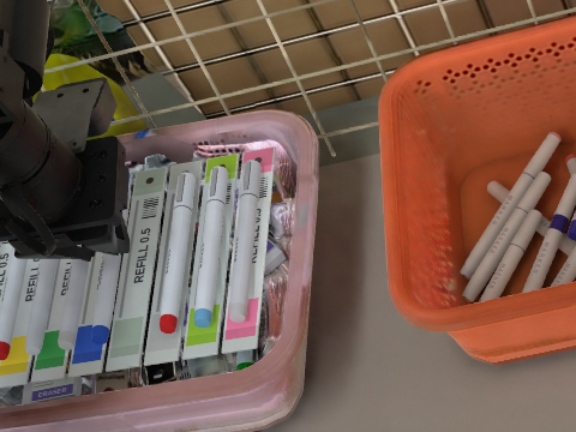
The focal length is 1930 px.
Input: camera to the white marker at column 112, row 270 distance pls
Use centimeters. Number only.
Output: 139
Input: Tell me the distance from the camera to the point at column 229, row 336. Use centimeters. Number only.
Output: 133
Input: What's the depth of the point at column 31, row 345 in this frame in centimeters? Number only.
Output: 137
